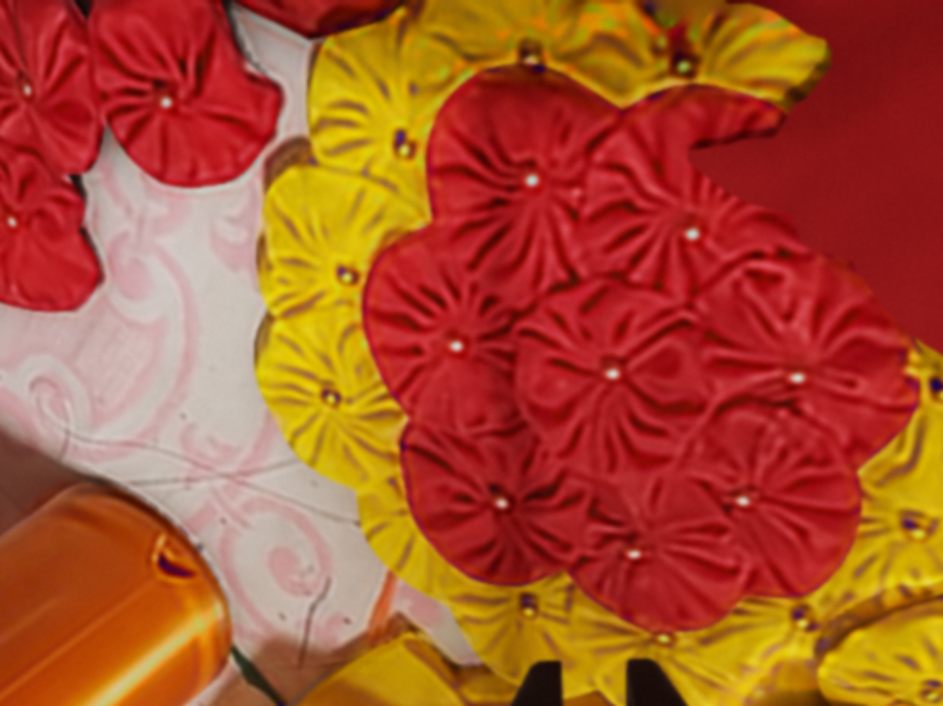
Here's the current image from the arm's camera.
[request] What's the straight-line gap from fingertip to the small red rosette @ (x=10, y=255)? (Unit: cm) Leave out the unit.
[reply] 27.0
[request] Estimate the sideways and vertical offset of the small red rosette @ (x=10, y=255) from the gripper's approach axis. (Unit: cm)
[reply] 16.5 left / 2.5 down
